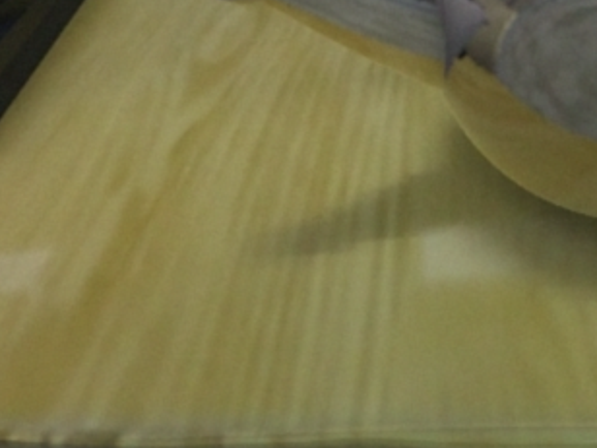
(1) I'm trying to figure out how much farther back point (330, 181) is than point (400, 28). Any idea?
Solution: 0.063 m.
(2) What's the depth to point (39, 231)?
Solution: 0.290 m.
(3) Using depth, how far is point (400, 28) from point (280, 406)?
Solution: 0.103 m.
(4) Tell me which of point (0, 59) and point (458, 251) sits nearer to the lens.
Solution: Point (458, 251).
